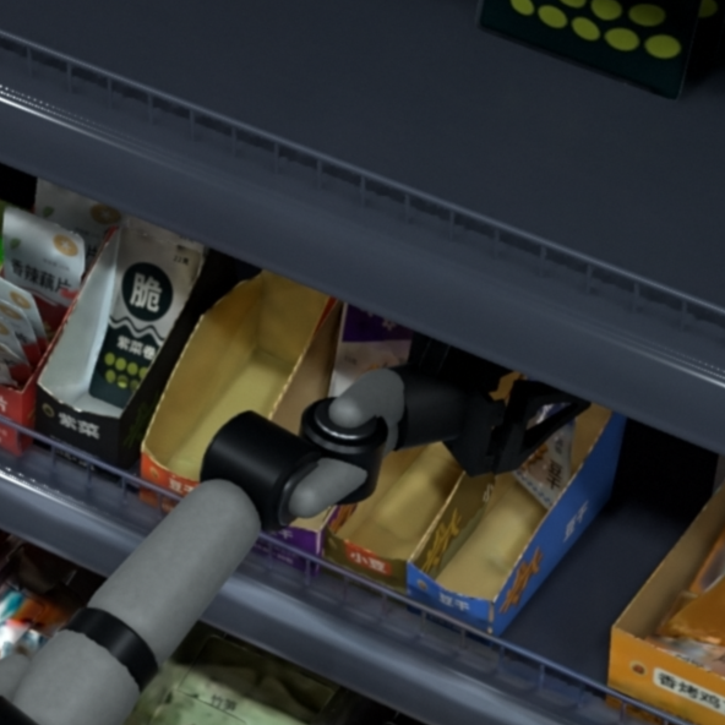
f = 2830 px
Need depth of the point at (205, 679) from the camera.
About 2.34 meters.
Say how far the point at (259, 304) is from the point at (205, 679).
About 0.36 meters.
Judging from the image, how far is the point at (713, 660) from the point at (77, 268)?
About 0.55 meters.
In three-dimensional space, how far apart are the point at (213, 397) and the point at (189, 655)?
About 0.30 meters.
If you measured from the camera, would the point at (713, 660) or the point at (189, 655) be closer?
The point at (713, 660).
